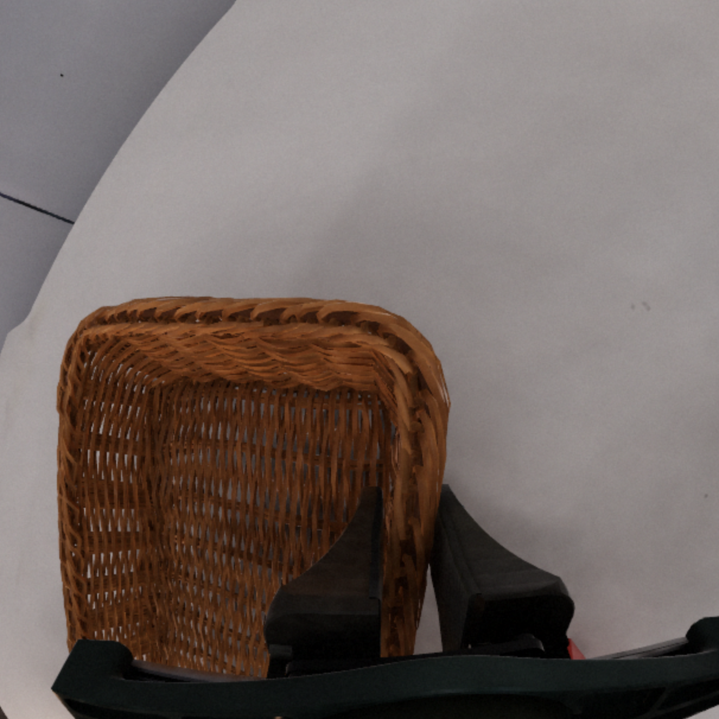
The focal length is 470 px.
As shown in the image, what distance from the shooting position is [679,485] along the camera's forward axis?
0.18 m

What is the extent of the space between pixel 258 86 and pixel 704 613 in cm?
42.2

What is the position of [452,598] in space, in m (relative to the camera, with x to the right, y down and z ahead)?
(0.023, 0.061, 0.107)

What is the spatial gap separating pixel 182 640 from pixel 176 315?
0.20 meters

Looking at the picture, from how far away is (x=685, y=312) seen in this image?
18.5 centimetres

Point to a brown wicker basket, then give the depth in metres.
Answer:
(293, 338), 0.166 metres

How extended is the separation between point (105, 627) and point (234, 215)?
0.26 metres

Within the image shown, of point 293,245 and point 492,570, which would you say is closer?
point 492,570

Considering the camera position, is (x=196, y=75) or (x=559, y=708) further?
(x=196, y=75)

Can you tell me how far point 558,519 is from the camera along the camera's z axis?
200mm

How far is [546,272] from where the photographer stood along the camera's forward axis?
0.21m

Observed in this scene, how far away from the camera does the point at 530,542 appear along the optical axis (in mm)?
203

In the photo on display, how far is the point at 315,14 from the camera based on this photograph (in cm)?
27.8

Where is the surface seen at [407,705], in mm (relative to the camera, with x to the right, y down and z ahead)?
(7, 56, 61)

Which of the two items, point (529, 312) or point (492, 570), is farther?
point (529, 312)

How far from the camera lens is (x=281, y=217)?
0.27 meters

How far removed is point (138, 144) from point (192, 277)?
0.15m

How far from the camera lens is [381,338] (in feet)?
0.46
